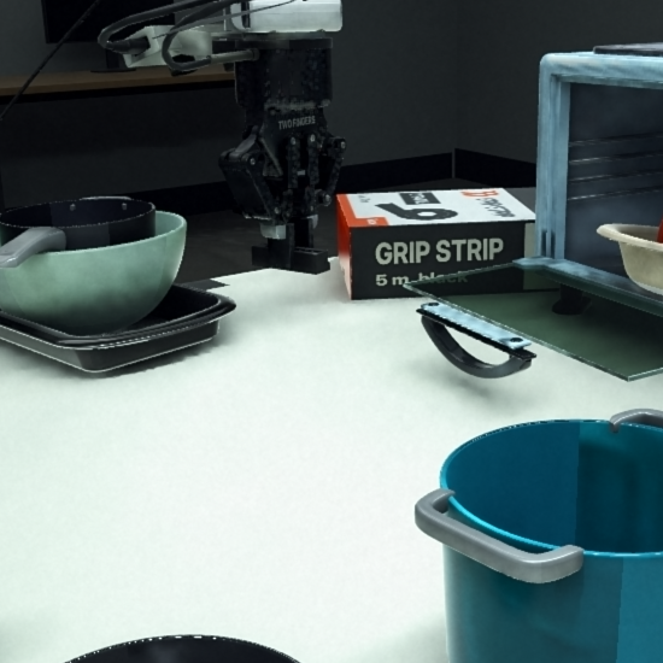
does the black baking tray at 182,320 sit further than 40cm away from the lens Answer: Yes
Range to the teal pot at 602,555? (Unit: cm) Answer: Seen from the camera, the teal pot at 602,555 lies at a depth of 32.7cm.
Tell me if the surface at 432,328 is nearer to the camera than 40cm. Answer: No
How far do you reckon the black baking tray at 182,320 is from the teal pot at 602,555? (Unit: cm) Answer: Between the black baking tray at 182,320 and the teal pot at 602,555, the distance is 49.2cm.
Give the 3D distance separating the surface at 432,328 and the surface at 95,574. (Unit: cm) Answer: The distance separating the surface at 432,328 and the surface at 95,574 is roughly 32.0cm.
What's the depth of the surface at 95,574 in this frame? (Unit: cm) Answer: Seen from the camera, the surface at 95,574 lies at a depth of 48.9cm.
